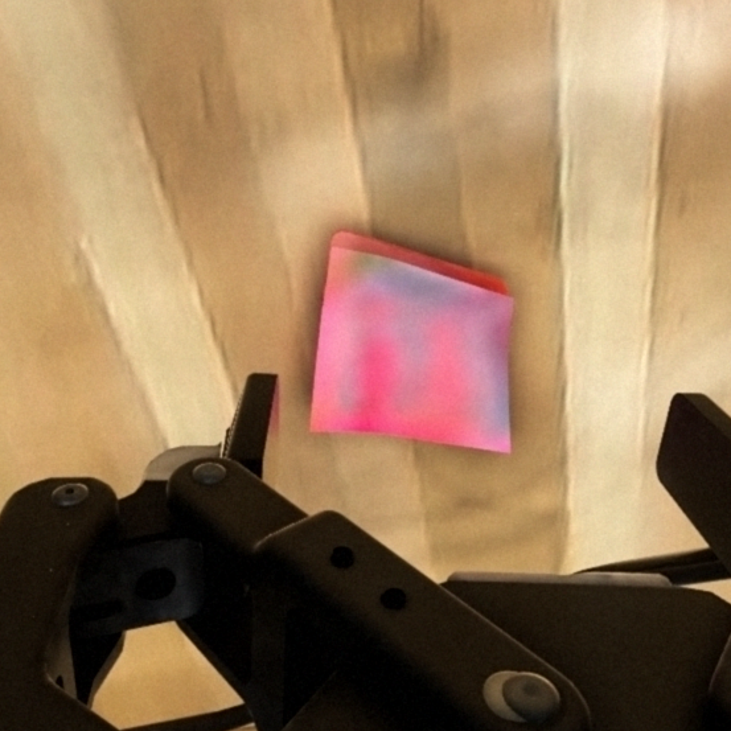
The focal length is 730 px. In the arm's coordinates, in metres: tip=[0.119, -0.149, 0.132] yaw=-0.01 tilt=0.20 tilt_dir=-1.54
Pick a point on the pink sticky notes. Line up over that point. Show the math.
Pink sticky notes: pixel (381, 374)
Where the gripper would land: (444, 301)
Gap right in the picture ≈ -0.016 m
Gap up in the picture ≈ -0.028 m
Picture right, in the arm's axes = (cos(yaw), sin(yaw)) = (cos(-0.01), sin(-0.01)) = (1.000, -0.010)
Picture up, in the arm's axes = (-sin(yaw), cos(yaw)) = (0.010, 1.000)
Move = gap right × picture right + gap up × picture up = -0.016 × (1.000, -0.010) + (-0.028) × (0.010, 1.000) = (-0.016, -0.028) m
Target = tip + move = (0.119, -0.149) + (-0.016, -0.028) = (0.103, -0.177) m
Length of the move = √((-0.016)² + (-0.028)²) = 0.032 m
Already lined up (within 0.02 m)? 0.032 ≥ 0.02, so no
